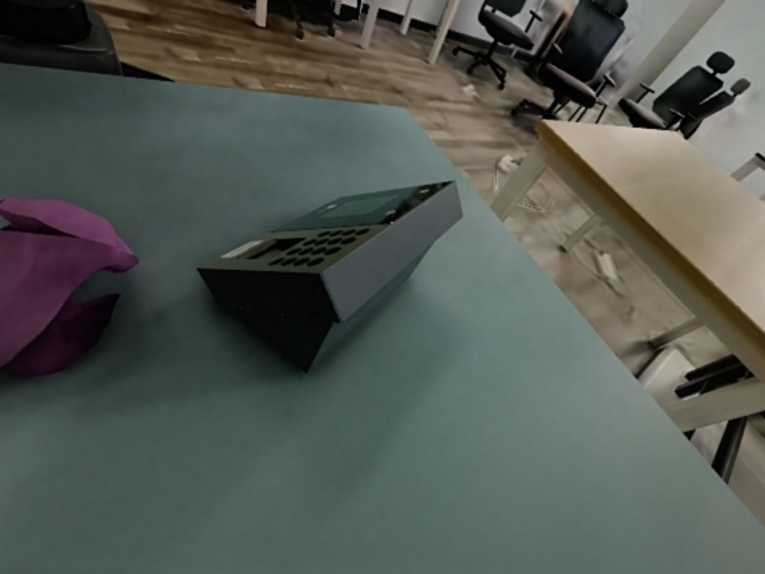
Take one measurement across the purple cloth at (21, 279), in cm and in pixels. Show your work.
Real size ~ 9.3 cm
Edges: (21, 198), (21, 376)
Size in the image = 376 - 198 = 178 px
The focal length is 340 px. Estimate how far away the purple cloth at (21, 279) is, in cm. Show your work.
Distance = focal length * real size / size in the image = 340 * 9.3 / 178 = 17.8 cm
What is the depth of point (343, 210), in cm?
27.1
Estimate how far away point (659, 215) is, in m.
0.782
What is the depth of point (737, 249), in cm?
88.2
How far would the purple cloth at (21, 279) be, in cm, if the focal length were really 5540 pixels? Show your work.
Distance = focal length * real size / size in the image = 5540 * 9.3 / 178 = 289.4 cm
